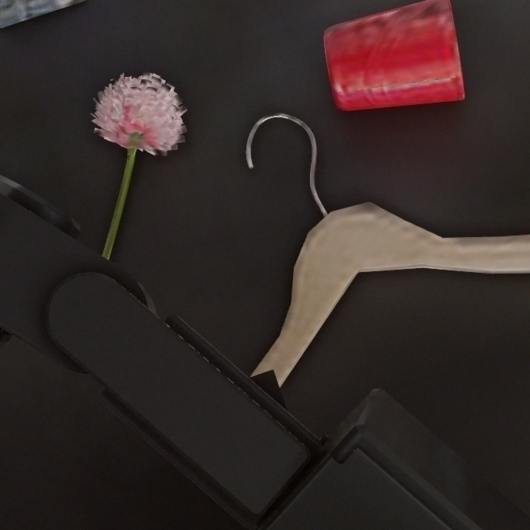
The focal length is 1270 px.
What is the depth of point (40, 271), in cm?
63.6
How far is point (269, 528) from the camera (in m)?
0.622
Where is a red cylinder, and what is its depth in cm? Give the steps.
Location: (399, 45)
Endpoints: (327, 66), (458, 48)
Size in pixels = √((458 - 327)² + (66 - 48)²) = 132 px
Physical size ≈ 9.1 cm
Distance from the camera = focal length × physical size / size in pixels = 1270 × 9.1 / 132 = 87.6 cm
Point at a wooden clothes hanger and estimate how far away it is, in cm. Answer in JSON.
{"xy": [372, 230], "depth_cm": 90.2}
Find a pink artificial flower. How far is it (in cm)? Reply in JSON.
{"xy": [132, 106], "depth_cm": 90.9}
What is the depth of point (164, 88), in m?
0.920
